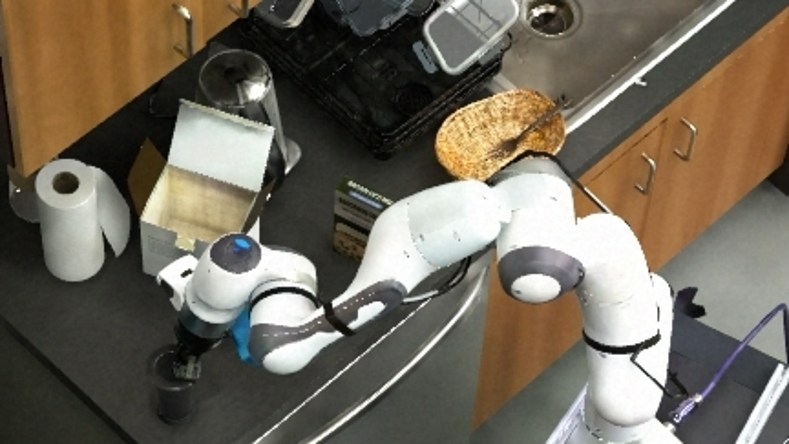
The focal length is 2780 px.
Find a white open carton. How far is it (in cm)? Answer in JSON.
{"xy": [210, 150], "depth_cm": 434.2}
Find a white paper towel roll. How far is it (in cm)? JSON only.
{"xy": [81, 200], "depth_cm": 425.3}
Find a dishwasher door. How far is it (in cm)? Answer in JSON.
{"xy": [329, 443], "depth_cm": 458.4}
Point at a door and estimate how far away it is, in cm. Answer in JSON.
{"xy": [696, 170], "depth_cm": 520.2}
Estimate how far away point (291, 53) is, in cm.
466.9
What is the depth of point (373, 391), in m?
4.461
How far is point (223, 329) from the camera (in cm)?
404.1
